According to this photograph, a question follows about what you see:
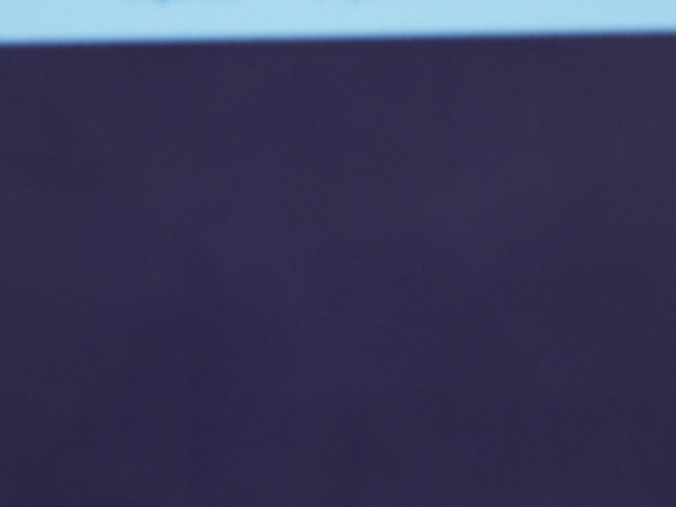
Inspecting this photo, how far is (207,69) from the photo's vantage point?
0.292ft

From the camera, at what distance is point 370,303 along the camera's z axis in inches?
3.60

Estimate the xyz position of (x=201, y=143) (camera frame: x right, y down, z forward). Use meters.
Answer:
(-0.011, -0.009, 0.090)

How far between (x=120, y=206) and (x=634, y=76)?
0.139 feet

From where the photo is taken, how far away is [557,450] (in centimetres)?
9.3

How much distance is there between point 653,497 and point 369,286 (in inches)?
1.18

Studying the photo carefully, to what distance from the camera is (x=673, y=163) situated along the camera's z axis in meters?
0.091

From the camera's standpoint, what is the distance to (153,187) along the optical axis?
3.54 inches

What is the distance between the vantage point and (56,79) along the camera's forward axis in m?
0.089

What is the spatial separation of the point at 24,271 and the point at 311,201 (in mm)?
24

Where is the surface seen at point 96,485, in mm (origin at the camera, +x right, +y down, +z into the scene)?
(-20, 19, 93)

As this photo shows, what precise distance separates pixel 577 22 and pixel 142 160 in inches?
1.43

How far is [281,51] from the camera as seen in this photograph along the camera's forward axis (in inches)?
3.51

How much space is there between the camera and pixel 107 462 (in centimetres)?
9.2

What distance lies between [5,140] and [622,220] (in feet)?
0.164

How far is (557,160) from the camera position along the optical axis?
0.297 feet

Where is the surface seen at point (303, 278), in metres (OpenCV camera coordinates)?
(-0.003, 0.002, 0.091)
